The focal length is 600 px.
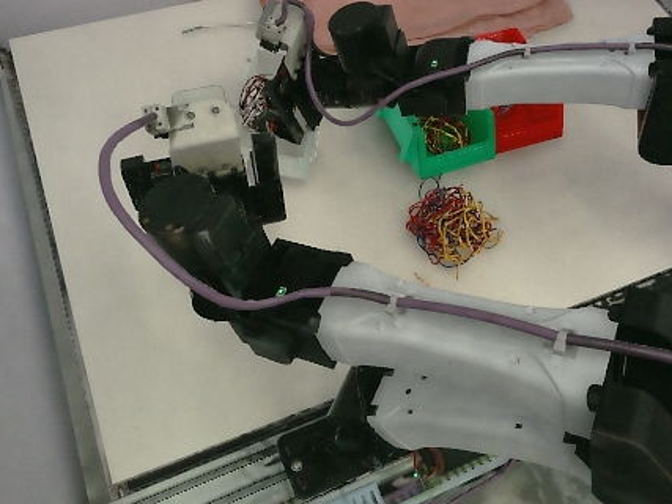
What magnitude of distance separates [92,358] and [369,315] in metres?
0.44

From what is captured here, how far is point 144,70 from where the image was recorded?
914 millimetres

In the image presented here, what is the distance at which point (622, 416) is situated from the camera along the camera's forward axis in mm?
303

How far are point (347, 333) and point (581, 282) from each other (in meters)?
0.54

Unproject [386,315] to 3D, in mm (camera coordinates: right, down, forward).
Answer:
(32, 41, 388)

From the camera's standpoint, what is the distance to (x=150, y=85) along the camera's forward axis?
35.44 inches

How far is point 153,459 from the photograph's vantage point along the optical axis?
651 millimetres

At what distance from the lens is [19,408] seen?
526 millimetres

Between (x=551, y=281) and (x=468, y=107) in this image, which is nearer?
(x=468, y=107)

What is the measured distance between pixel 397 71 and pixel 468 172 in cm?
27.7

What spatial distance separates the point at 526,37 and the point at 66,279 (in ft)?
2.69

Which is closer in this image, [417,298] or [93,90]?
[417,298]

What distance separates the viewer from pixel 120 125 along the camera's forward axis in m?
0.86

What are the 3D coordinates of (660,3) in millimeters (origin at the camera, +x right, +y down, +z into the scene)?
(616, -472, 1164)

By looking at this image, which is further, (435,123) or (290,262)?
(435,123)

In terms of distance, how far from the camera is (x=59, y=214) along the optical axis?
2.555 ft

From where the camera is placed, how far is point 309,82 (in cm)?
69.3
